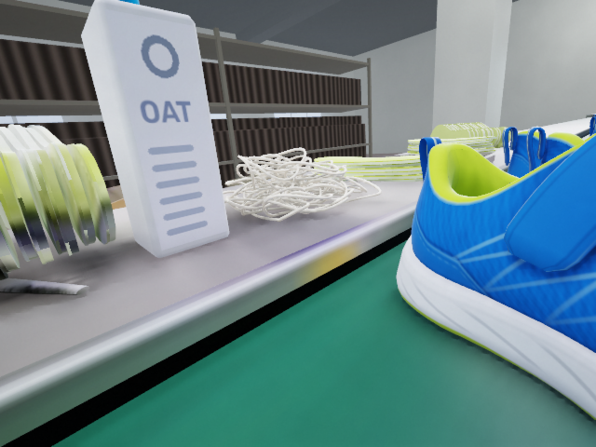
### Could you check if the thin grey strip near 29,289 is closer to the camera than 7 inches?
yes

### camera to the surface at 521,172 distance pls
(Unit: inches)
7.2

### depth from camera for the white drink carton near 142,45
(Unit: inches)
4.8

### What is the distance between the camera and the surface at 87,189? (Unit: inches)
4.7

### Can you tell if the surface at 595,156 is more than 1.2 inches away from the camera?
yes

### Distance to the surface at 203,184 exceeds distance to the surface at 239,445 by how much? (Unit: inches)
3.0

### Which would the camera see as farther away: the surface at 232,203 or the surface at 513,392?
surface at 232,203

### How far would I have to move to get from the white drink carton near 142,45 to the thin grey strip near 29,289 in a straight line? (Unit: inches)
4.3

